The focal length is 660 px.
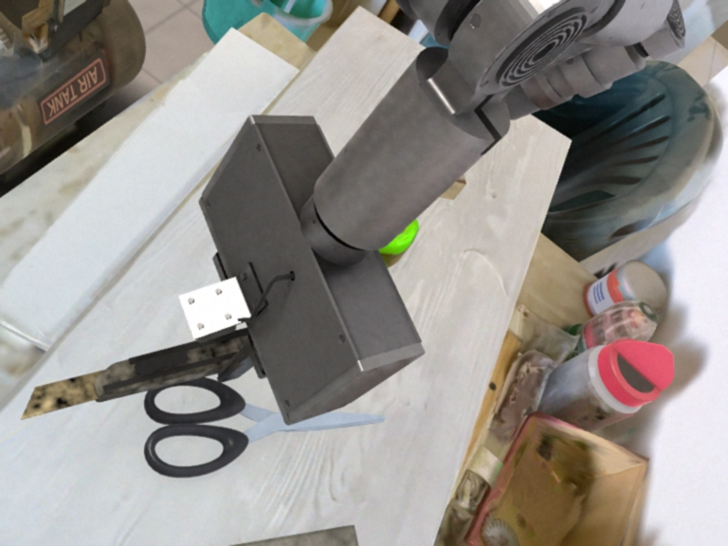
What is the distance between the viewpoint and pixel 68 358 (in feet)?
1.56

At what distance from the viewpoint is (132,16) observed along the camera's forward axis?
1401 mm

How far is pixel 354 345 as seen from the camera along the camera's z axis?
0.31 meters

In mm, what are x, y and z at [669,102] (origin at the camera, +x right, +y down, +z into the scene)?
(492, -274, 1060)

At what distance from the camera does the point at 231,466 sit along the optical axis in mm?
478

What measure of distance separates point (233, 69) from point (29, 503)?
49.9cm

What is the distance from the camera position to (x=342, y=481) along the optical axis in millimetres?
504

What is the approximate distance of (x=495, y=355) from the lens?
2.055ft

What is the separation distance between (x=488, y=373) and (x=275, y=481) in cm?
22.9

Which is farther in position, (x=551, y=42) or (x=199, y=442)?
(x=199, y=442)

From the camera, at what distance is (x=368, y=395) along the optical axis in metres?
0.55

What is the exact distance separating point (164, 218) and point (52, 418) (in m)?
0.22

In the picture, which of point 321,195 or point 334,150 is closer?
point 321,195

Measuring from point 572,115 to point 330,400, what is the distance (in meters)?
1.09

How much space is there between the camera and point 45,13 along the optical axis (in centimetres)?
110.9

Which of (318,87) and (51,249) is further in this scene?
(318,87)

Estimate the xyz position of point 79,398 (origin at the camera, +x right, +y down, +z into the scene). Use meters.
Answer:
(-0.174, 0.077, 0.401)

